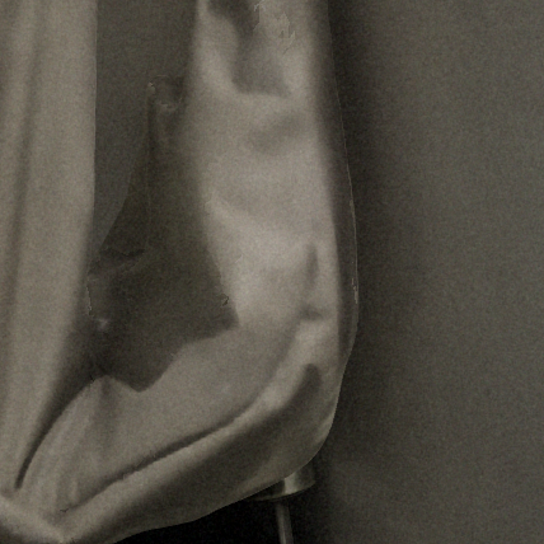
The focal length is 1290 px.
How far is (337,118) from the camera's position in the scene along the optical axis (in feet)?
1.83

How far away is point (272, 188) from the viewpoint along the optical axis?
52.8 cm

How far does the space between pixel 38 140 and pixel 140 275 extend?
0.08 meters

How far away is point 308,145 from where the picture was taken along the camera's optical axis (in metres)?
0.54

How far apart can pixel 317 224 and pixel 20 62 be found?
0.13 metres

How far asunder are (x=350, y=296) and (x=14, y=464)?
6.04 inches

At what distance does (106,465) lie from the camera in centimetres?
51.3

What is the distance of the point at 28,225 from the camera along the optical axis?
20.59 inches

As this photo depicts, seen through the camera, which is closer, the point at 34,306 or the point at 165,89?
the point at 34,306

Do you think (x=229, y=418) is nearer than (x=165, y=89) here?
Yes

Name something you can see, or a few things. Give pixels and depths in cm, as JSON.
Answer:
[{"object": "white shoulder bag", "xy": [148, 371], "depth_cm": 52.0}]

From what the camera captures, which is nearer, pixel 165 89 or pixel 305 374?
pixel 305 374

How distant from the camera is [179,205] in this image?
53.5cm

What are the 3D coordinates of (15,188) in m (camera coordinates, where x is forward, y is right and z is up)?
(0.515, -0.102, 0.033)

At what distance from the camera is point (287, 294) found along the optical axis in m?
0.52

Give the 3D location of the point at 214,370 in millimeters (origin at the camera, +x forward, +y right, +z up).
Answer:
(510, -23, -39)

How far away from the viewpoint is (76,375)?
549mm
